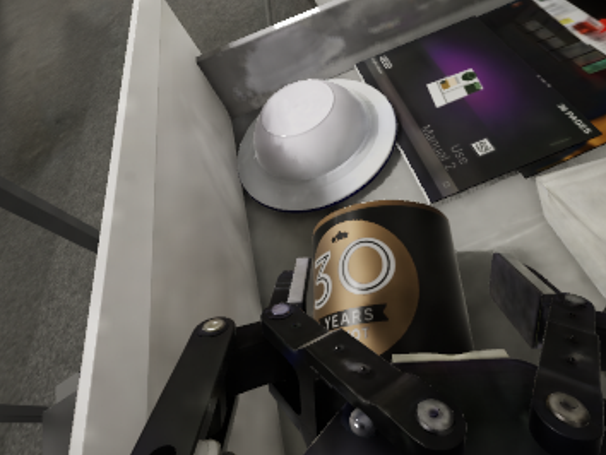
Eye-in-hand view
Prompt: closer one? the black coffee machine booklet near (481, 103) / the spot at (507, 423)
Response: the spot at (507, 423)

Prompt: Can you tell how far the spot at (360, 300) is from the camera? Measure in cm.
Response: 17.5 cm

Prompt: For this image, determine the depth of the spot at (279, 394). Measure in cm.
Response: 11.3 cm

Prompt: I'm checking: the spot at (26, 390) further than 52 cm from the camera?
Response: yes

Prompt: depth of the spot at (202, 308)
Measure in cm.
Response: 21.5 cm

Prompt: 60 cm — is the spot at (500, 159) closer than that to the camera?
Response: yes

